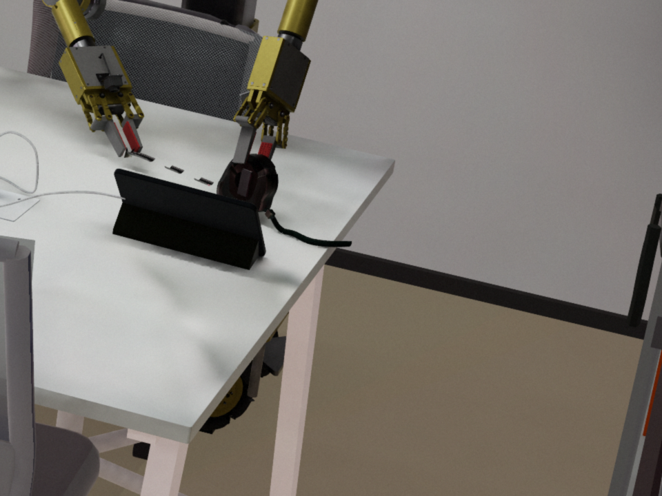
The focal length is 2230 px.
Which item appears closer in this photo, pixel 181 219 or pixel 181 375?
pixel 181 375

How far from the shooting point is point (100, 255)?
332.6 centimetres

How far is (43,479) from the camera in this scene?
317.3 cm

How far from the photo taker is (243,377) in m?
4.47

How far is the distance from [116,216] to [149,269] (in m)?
0.20

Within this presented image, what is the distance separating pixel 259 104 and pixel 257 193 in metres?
0.14

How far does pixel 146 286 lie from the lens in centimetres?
324.8

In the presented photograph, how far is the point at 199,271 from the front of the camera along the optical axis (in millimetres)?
3330

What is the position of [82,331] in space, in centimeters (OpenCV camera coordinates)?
(-34.2, 11.5, 306.8)

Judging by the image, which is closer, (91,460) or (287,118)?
(91,460)

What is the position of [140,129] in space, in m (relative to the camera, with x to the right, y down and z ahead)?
(-0.332, -0.206, 3.874)

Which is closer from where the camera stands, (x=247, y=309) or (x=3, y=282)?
(x=3, y=282)

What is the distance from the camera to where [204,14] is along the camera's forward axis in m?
4.13

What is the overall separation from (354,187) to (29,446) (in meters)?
1.08

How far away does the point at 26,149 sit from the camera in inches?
145.54

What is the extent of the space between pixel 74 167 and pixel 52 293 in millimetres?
521

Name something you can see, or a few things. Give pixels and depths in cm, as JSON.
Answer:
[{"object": "black tape measure", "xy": [259, 189], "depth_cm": 352.2}, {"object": "black tablet", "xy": [215, 240], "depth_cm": 338.1}]

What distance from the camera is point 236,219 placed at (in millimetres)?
3337
